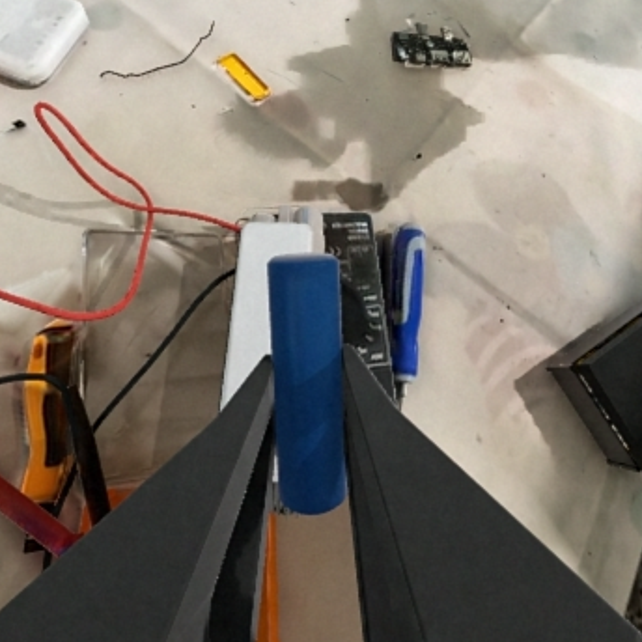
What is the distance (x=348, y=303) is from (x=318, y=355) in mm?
120

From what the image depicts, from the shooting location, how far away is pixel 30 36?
201 mm

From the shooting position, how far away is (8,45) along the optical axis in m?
0.20

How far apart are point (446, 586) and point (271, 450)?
0.06m

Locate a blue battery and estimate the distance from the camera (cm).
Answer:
[293,320], 9.9 cm

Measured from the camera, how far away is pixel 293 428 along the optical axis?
0.357ft

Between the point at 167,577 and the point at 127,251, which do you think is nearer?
the point at 167,577

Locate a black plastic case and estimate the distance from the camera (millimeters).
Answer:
(564,370), 254 millimeters

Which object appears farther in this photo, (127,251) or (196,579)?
(127,251)

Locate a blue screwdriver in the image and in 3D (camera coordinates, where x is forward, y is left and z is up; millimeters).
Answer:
[404,368], at (231, -42, -16)

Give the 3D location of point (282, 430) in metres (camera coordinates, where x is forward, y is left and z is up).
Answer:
(0.111, 0.011, -0.022)

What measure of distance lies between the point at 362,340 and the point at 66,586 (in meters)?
0.18

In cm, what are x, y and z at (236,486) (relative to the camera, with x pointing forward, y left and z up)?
(7.1, 1.4, -2.2)

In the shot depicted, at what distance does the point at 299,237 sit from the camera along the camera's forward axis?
0.620 ft

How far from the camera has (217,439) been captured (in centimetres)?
7.6

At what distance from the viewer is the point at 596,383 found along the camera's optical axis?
0.775ft

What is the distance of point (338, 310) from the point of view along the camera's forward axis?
0.10 m

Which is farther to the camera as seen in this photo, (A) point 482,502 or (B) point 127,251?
(B) point 127,251

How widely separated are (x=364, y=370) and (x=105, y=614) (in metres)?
0.06

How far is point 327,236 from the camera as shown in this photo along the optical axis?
8.81 inches
